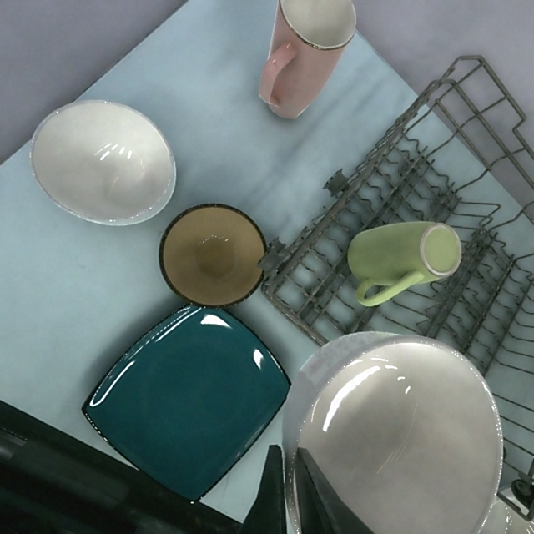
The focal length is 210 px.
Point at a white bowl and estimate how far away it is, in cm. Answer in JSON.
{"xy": [101, 138], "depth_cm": 23.1}
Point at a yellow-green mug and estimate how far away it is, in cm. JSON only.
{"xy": [435, 251], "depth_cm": 22.2}
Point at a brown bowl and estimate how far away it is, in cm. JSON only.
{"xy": [195, 263], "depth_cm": 26.5}
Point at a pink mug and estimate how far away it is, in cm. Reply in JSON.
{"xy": [305, 61], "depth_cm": 21.9}
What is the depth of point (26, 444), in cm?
23.2
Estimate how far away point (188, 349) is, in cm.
26.0
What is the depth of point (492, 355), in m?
0.38
